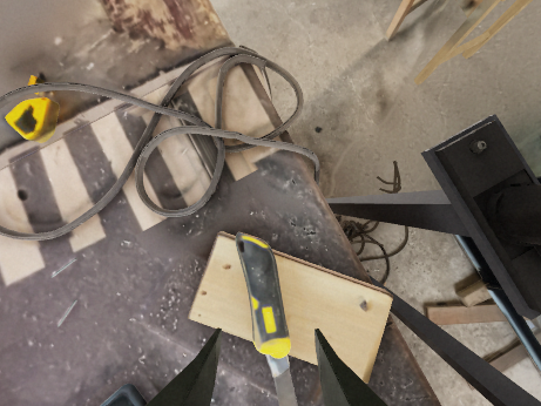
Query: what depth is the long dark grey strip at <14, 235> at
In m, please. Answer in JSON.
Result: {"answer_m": 0.237}
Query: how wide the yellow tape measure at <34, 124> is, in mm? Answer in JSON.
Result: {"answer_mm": 56}
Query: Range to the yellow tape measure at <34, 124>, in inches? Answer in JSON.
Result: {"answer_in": 9.3}
